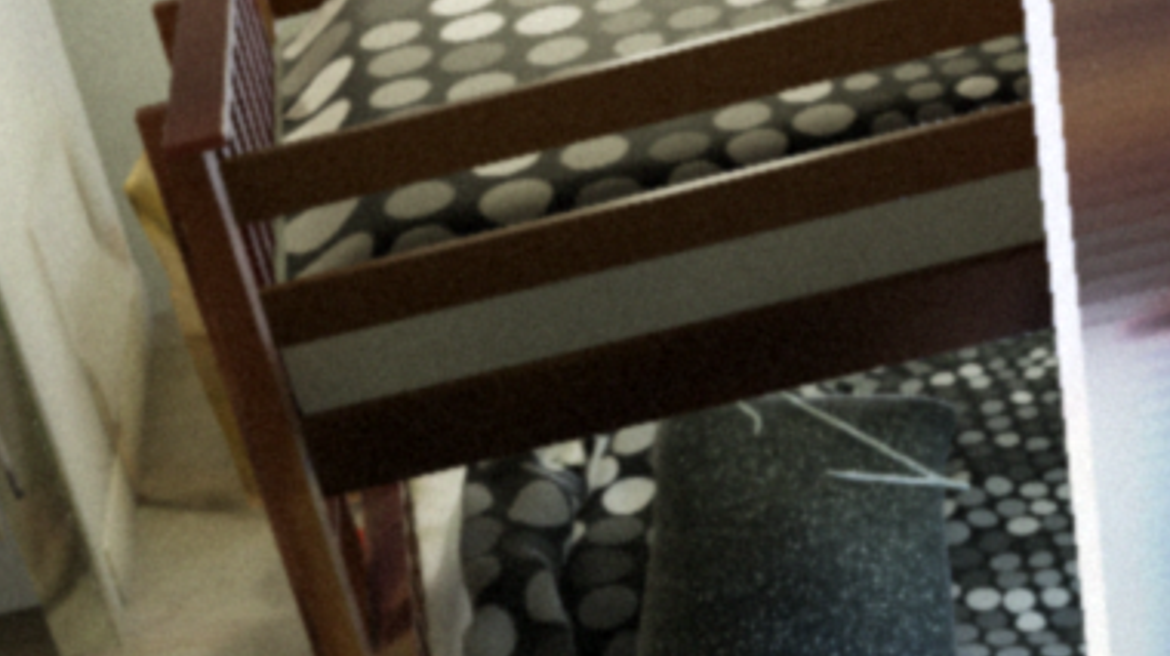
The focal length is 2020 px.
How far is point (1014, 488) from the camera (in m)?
2.92
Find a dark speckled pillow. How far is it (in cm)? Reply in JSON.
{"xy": [842, 626], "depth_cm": 260.3}
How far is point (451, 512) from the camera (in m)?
3.28
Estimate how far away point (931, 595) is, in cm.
268.0
